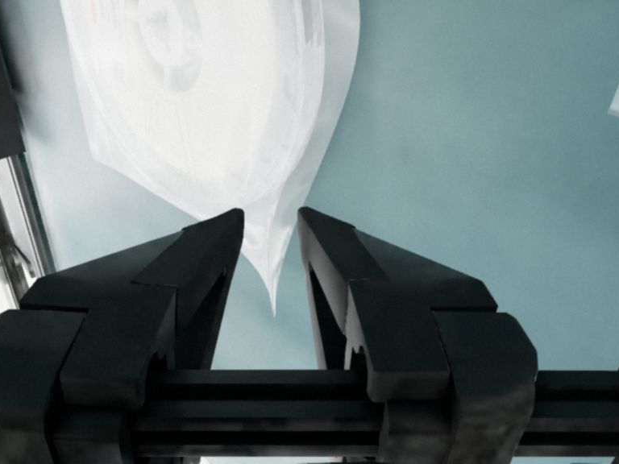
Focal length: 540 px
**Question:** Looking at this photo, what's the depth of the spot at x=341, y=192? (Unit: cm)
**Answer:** Approximately 22.1 cm

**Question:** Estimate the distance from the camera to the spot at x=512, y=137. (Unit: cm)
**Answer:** Approximately 16.3 cm

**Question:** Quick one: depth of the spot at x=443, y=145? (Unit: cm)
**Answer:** Approximately 18.0 cm

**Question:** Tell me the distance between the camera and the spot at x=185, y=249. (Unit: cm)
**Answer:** Approximately 11.5 cm

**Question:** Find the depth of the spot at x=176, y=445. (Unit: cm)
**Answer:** Approximately 8.5 cm

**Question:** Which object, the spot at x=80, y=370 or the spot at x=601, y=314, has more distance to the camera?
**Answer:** The spot at x=601, y=314

